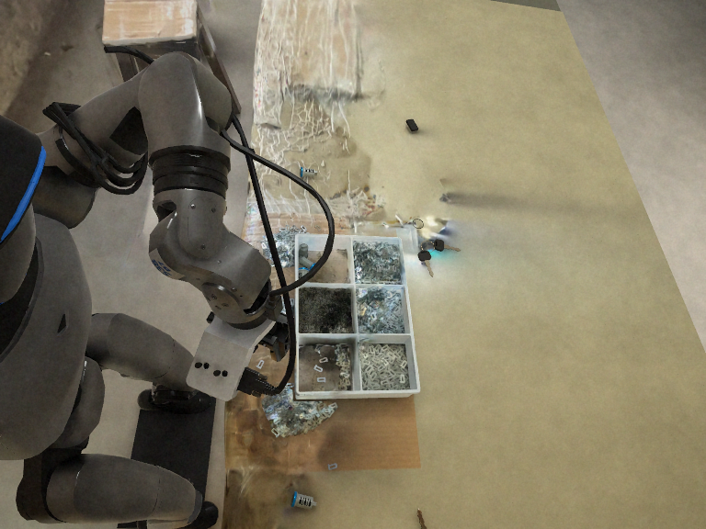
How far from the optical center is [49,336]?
40.5cm

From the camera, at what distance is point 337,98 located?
882mm

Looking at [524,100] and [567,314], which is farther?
[524,100]

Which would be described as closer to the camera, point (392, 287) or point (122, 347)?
point (392, 287)

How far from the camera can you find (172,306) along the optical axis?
152.0cm

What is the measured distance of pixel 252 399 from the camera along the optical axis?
23.26 inches

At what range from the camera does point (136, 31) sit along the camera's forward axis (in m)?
1.362

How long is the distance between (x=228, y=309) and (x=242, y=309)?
13 millimetres

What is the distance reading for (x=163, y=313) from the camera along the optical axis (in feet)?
4.944

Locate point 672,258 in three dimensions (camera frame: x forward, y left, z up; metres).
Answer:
(1.720, -1.208, 0.023)

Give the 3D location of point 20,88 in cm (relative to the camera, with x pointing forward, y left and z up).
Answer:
(186.6, 136.3, 72.2)

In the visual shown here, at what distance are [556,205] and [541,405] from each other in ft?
1.261

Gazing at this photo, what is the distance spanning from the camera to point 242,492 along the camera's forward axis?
0.539 metres

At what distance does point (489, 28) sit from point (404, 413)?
36.69 inches

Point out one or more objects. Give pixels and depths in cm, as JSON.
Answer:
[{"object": "white compartment tray", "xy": [341, 275], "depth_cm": 69.7}]

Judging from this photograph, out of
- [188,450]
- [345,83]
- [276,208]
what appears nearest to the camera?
[276,208]

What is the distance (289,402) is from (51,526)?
1093 mm

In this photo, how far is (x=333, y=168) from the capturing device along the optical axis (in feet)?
2.616
